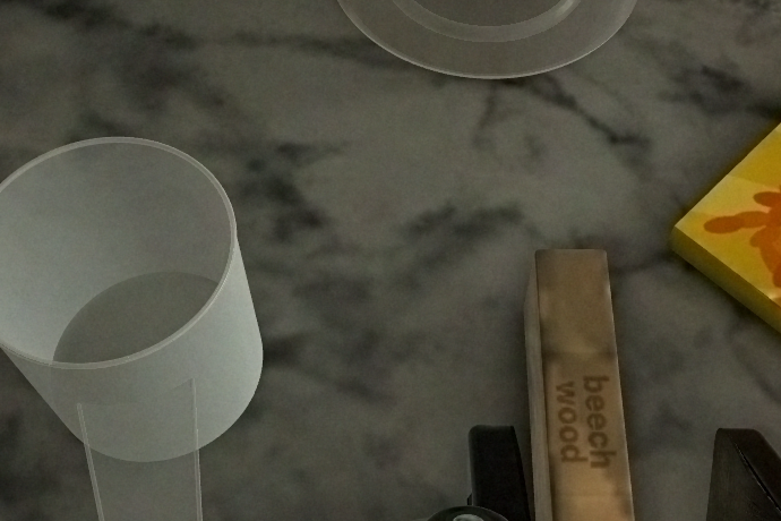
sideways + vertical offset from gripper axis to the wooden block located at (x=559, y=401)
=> It needs 0.005 metres left and 0.004 metres up.
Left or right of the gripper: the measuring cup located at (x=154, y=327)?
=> Left, no doubt.
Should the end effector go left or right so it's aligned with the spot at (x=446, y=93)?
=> Left, judging by the image.
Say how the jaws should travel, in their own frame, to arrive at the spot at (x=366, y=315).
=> Estimate: 0.042 metres left, 0.008 metres up and 0.063 metres forward.
